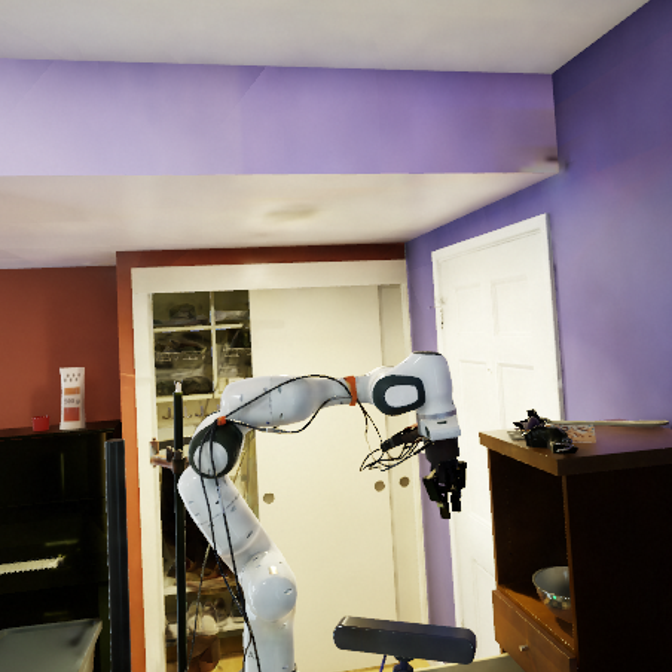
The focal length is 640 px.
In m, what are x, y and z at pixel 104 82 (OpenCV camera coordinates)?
(-0.630, -0.697, 1.682)

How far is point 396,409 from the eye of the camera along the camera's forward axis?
1350mm

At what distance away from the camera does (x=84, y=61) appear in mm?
1671

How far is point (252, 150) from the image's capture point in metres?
1.76

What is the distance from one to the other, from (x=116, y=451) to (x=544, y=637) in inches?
38.25

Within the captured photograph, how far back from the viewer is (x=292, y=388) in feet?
4.43

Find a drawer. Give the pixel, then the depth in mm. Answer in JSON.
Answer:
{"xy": [559, 663], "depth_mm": 1345}

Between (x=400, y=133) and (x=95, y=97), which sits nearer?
(x=95, y=97)

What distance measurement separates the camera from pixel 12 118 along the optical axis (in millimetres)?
1637

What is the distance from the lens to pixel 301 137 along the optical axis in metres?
1.79

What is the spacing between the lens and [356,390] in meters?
1.47

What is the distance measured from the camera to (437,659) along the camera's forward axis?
78.6 cm

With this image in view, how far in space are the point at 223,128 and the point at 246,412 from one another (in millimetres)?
853

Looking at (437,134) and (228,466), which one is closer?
(228,466)

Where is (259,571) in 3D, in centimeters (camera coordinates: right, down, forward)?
(-16.3, 48.3, 137.5)

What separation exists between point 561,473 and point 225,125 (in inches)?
48.58

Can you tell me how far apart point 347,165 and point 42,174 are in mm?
826
